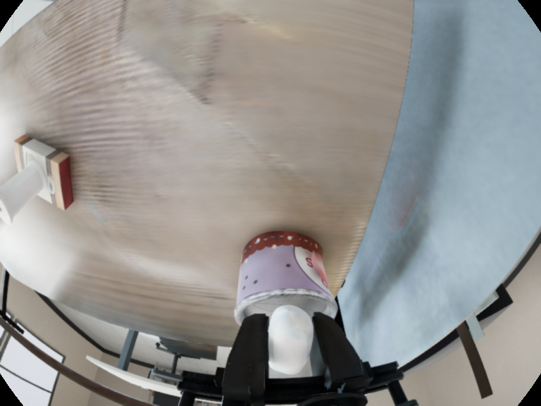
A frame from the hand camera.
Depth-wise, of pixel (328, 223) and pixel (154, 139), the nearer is pixel (154, 139).
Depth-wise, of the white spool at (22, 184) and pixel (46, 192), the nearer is the white spool at (22, 184).
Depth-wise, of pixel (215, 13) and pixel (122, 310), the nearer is pixel (215, 13).
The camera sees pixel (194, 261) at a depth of 17.9 centimeters.
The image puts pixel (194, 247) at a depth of 16.9 centimeters.
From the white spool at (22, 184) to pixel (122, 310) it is 24.4 centimeters.
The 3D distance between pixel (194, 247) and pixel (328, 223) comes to 10.7 centimeters.
